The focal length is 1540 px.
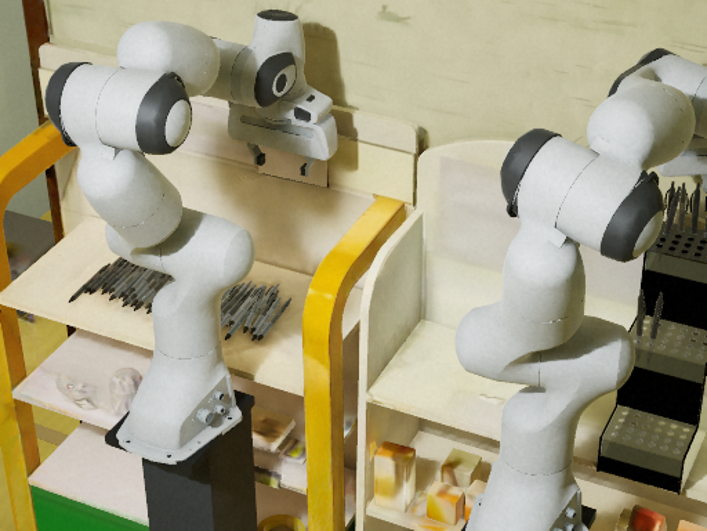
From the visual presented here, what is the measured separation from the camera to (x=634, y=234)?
1888 millimetres

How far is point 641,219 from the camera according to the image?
1.885 meters

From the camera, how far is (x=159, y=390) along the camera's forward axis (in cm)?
252.2

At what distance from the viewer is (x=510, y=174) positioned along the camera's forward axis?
76.95 inches

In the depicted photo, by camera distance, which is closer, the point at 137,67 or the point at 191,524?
the point at 137,67

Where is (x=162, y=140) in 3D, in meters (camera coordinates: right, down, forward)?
(-0.264, -0.173, 2.126)

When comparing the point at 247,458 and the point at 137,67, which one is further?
the point at 247,458

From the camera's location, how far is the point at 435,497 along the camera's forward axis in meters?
2.786

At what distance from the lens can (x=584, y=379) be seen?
2157mm

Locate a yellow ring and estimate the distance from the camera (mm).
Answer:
(297, 523), 3042 mm

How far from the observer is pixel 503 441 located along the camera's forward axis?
90.08 inches

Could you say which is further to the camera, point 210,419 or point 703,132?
point 210,419

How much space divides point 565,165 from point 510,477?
22.85 inches

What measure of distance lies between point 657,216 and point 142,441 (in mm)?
1023

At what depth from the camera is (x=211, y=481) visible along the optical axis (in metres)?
2.615

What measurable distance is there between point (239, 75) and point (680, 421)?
0.909m

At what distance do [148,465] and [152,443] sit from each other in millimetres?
152

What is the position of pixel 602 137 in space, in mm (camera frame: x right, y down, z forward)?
(315, -162, 1945)
